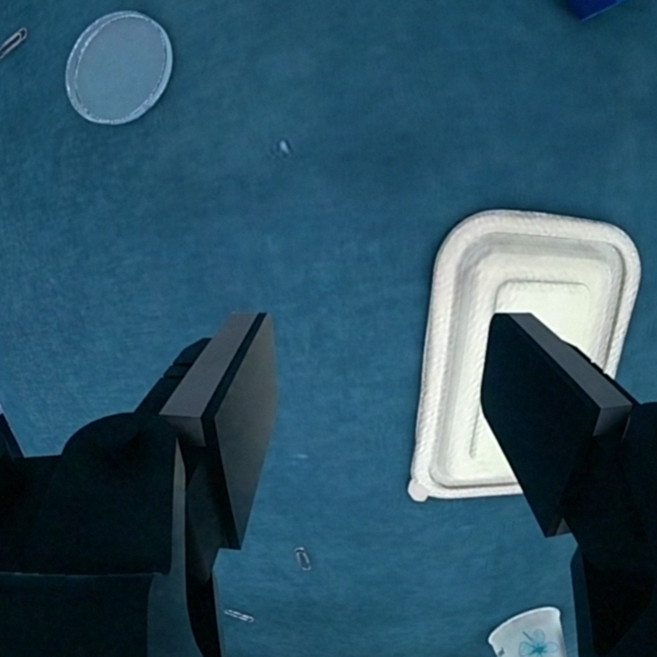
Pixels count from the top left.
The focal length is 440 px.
I want to know how far the clear round lid at <116, 46> is from the camera. Answer in millimeters. Number only.
175
What's the straight distance from the surface at <323, 56> over to the clear round lid at <116, 46>? Answer in millimeters. Number only.
110
What is the true 3D distance from the surface at <319, 378> to the surface at <333, 345>? Answer in millimeters. Number only.
21
How far is the surface at <71, 118> located from the surface at <480, 597>? Answer in millimeters. Number only.
463
Is the surface at <361, 492> less than 100 millimeters out from the lens?
No
